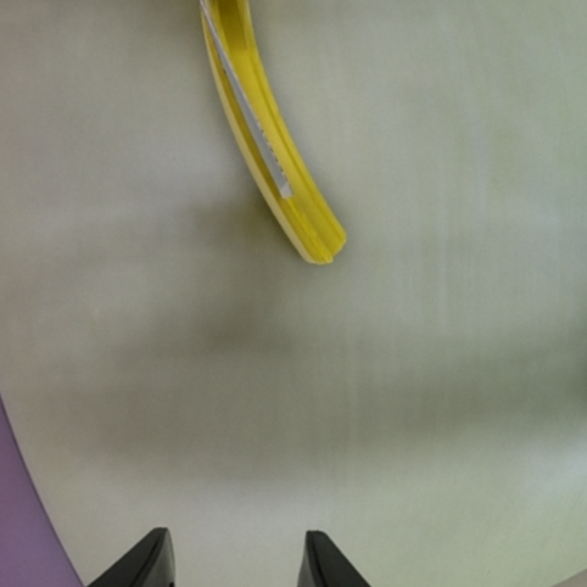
From the viewpoint of this photo, the point at (x=101, y=62) is 182 millimeters away.
In this image, the depth of the point at (x=496, y=46) is roughly 205 millimeters.
The camera's distance to the point at (x=185, y=546) is greater than its distance to the point at (x=269, y=51) by 57 millimeters.
Measured point to point, the point at (x=185, y=546) and the point at (x=518, y=70) are 394 millimeters apart.
As far as I can tell, the point at (x=499, y=91) is 212 millimeters from the camera.
The distance from the point at (x=269, y=51) to the point at (x=413, y=199) is 112 millimeters.
